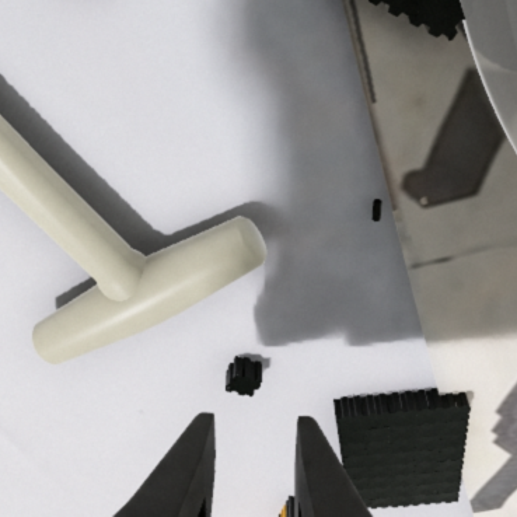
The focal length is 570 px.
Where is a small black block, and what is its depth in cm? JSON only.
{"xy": [244, 381], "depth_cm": 13.0}
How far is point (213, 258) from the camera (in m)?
0.10
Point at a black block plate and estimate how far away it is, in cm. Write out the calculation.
Position in the image: (384, 447)
Edge pixels: (340, 454), (466, 443)
Size in pixels = √((466 − 340)² + (454 − 443)²) = 126 px
Real size ≈ 3.3 cm
Depth = focal length × real size / size in pixels = 570 × 3.3 / 126 = 14.9 cm
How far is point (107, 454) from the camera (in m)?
0.16
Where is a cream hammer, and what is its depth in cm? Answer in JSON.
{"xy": [126, 297], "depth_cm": 10.4}
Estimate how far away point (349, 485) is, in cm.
8.2
